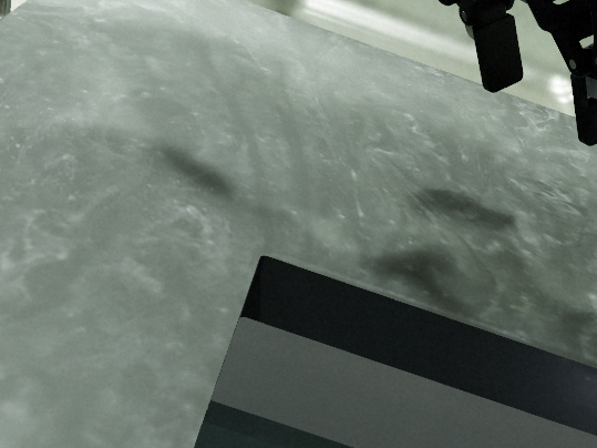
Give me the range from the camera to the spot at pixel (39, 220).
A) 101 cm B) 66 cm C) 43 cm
C)

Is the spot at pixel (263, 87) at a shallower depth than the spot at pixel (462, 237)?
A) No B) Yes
A)

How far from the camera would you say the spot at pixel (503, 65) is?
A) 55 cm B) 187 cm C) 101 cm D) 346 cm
A)

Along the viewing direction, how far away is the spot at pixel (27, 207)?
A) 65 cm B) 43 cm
B)

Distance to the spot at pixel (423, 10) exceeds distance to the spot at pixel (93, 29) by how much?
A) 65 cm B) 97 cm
A)

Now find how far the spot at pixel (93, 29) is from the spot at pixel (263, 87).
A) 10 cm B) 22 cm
A)

